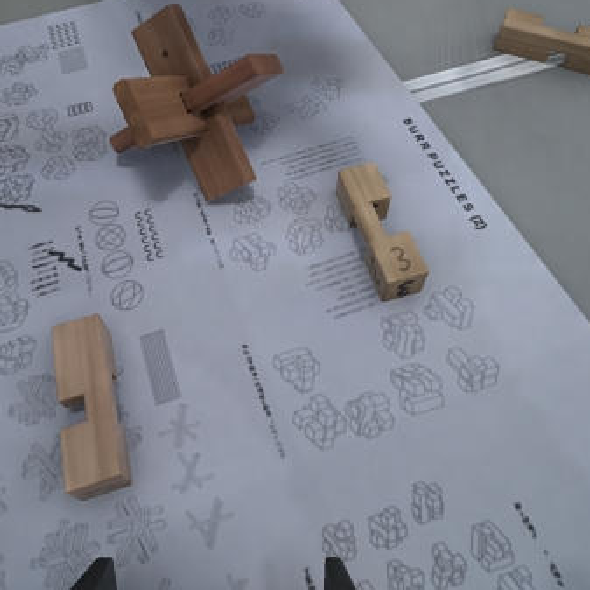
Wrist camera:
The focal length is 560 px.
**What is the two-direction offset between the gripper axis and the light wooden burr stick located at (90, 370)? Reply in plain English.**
Go 5.8 centimetres left and 1.3 centimetres down.

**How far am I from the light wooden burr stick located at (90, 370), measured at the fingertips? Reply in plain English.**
roughly 10.9 centimetres

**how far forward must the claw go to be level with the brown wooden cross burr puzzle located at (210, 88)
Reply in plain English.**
That'd be 16.1 centimetres.

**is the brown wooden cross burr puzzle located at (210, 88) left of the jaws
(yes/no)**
Yes

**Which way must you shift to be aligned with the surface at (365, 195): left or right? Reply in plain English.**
For the surface at (365, 195), it's right.

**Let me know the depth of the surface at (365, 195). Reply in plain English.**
25.1 centimetres.

